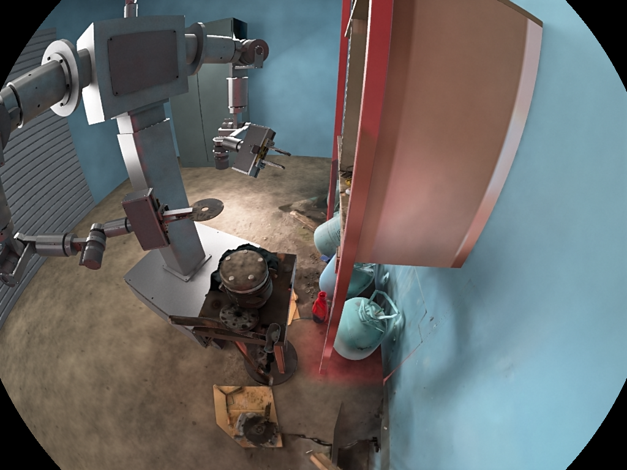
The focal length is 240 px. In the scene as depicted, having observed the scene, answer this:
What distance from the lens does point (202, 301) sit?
0.842 m

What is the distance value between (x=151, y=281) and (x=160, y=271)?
0.066m

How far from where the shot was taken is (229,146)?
745 millimetres

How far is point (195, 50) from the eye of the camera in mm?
580

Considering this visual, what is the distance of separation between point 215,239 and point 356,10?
43.97 inches

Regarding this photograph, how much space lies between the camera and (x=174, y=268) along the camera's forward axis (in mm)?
923

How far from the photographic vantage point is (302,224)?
1.888 meters

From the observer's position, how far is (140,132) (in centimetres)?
53.1

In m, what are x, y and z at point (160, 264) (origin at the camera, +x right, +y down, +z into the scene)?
(-0.732, 0.139, 0.971)

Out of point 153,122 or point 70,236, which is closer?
point 70,236

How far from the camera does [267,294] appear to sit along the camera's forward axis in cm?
58.6

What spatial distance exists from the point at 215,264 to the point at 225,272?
1.699ft

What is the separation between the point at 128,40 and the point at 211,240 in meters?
0.952

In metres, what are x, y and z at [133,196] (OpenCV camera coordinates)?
(-0.447, -0.095, 0.465)

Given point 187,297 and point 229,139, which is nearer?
point 229,139

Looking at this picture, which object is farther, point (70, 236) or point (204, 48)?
point (204, 48)

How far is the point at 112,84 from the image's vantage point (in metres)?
0.370
